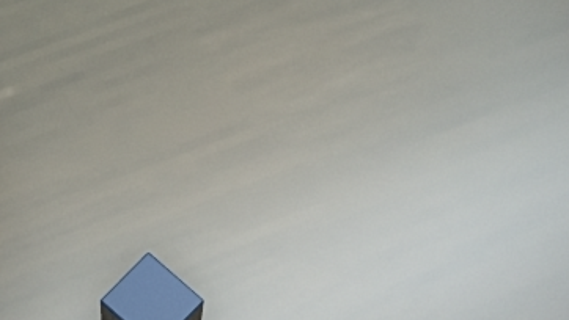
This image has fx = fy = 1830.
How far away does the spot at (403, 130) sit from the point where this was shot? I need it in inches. 26 inches
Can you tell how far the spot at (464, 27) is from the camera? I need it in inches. 27 inches
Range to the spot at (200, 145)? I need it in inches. 26 inches
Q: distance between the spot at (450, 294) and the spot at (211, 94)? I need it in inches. 4 inches
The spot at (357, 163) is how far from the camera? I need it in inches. 26 inches
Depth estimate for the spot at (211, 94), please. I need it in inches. 26 inches
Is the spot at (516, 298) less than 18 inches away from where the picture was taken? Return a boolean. false
